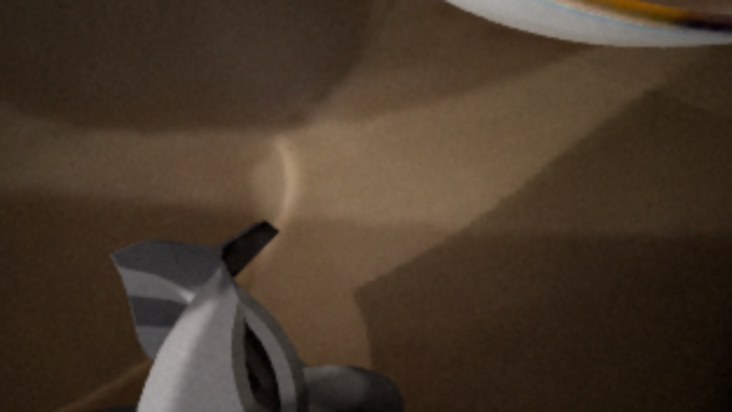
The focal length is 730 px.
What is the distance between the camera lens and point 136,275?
0.354 ft

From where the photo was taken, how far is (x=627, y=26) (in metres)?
0.15

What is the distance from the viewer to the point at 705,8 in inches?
8.45

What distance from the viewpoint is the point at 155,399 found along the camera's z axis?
0.292ft

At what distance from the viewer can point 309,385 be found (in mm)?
116

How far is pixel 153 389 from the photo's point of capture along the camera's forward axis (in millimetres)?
90

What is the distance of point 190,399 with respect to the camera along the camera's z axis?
88mm

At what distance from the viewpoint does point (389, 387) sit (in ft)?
0.40

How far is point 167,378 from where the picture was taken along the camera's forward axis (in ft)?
0.29
